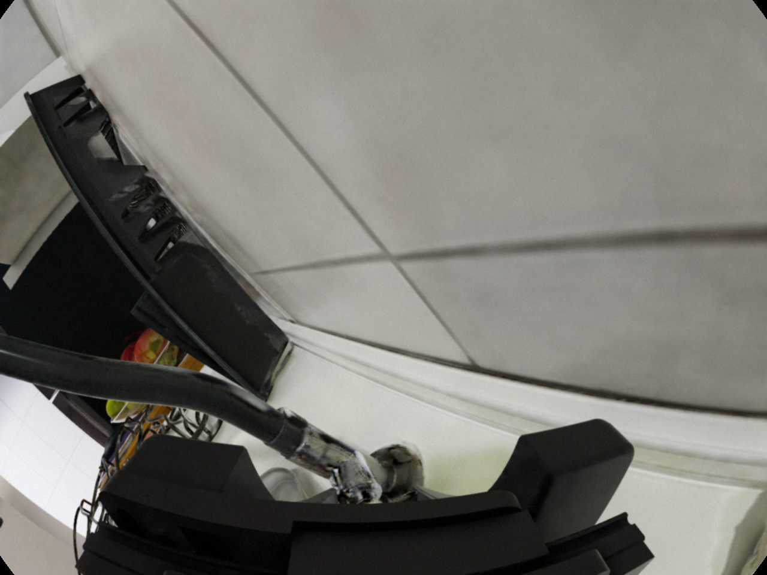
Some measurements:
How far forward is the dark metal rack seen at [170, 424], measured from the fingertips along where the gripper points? 17.7 centimetres
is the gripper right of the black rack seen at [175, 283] yes
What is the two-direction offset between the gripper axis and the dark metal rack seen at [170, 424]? left 24.9 centimetres / down 11.3 centimetres
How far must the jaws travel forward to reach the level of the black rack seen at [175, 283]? 17.4 centimetres
